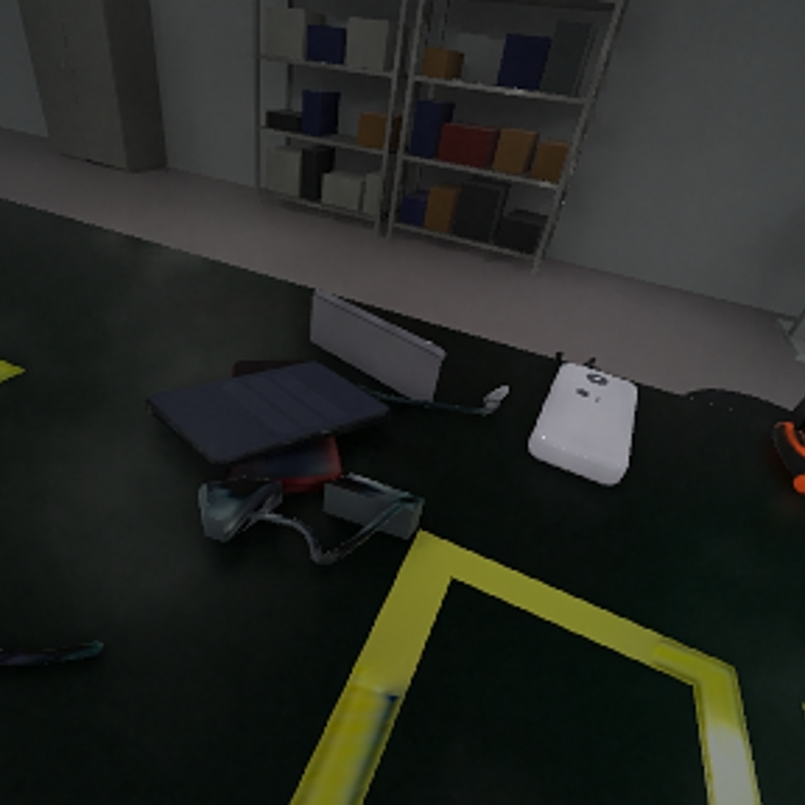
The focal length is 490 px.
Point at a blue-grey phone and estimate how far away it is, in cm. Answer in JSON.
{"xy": [289, 417], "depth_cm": 38.8}
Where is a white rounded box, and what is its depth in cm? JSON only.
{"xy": [593, 437], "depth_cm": 40.3}
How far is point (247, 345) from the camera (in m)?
0.519
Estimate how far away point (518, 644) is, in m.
0.278
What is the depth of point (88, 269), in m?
0.634
